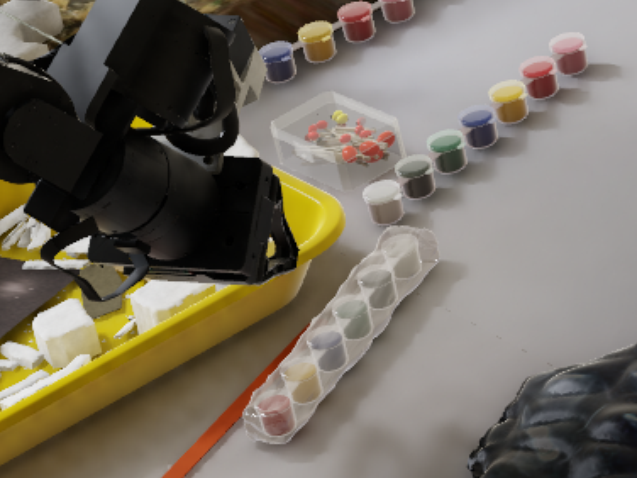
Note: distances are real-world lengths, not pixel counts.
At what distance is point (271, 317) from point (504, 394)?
19.2 cm

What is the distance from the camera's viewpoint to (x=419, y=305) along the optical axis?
8.497ft

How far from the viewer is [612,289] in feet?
8.385

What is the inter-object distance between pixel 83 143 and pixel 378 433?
28.7 centimetres

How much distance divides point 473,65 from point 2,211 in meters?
0.317

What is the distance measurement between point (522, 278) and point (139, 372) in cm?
23.0

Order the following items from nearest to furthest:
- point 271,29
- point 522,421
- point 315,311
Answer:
point 522,421 → point 315,311 → point 271,29

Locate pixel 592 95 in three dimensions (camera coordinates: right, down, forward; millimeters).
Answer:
(171, -89, 2766)

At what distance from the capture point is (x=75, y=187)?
2325mm

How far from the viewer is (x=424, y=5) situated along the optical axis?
2929 mm

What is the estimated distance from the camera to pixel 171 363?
258.2cm

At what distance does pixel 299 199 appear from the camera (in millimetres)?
2642

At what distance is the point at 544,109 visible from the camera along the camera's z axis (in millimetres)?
2765

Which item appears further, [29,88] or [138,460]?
[138,460]

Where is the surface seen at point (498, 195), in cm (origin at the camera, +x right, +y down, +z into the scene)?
(10.9, -2.6, 268.2)

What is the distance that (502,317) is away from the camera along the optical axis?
8.386 ft

